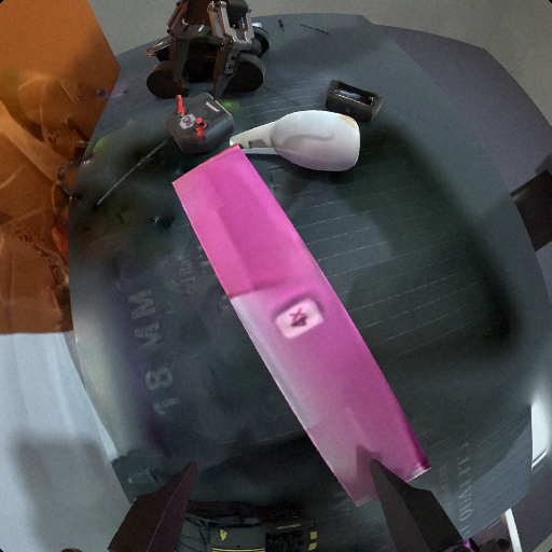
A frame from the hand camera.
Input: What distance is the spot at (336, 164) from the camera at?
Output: 263 mm
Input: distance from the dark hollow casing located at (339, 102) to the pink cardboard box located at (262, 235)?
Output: 276 mm
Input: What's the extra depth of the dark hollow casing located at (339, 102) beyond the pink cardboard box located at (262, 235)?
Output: 151 mm
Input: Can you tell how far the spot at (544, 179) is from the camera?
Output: 310 mm
